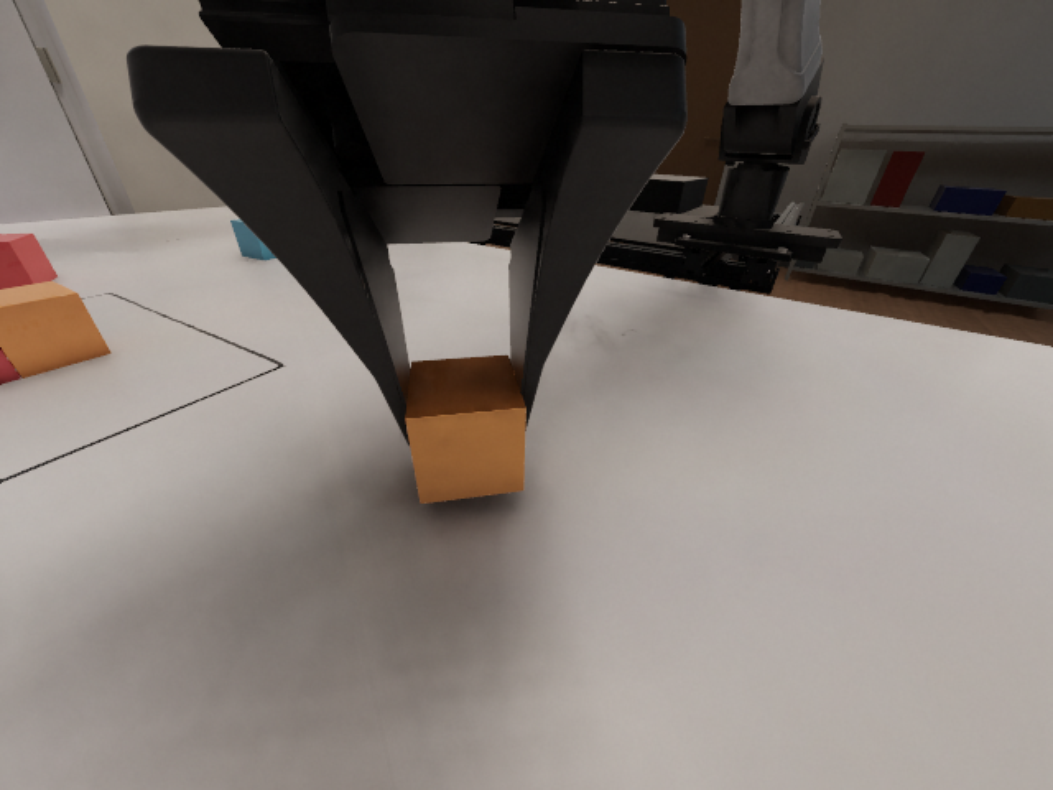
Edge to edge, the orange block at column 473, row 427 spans 3.9 cm.
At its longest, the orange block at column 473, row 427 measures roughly 5.5 cm.
